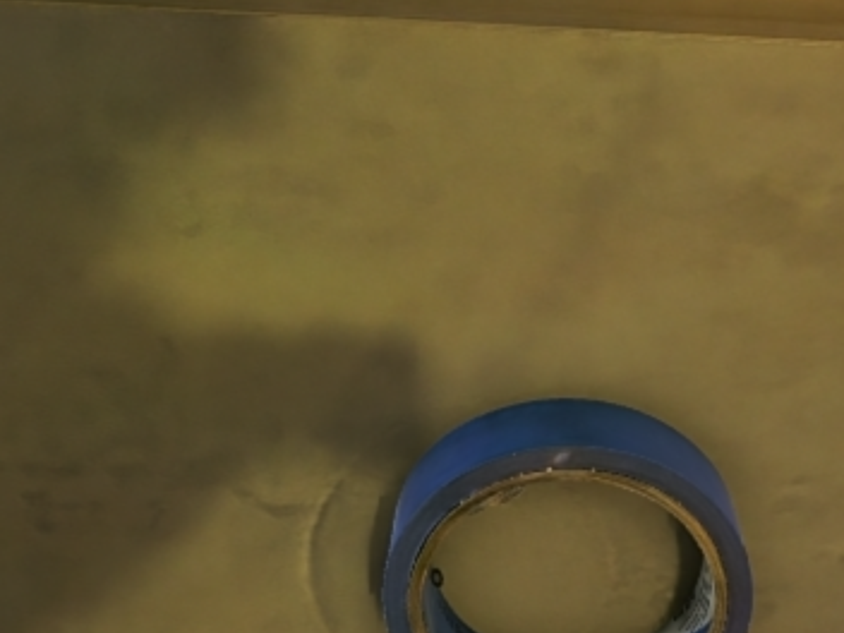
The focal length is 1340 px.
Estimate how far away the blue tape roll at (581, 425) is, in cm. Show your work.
True span ≈ 9.2 cm
Opposite edges: (386, 570), (750, 570)
Apparent span = 750 - 386 = 364 px
Distance = focal length · true span / apparent span = 1340 · 9.2 / 364 = 33.9 cm
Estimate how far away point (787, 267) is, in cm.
32.4
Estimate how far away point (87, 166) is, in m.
0.314
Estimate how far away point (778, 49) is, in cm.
29.9
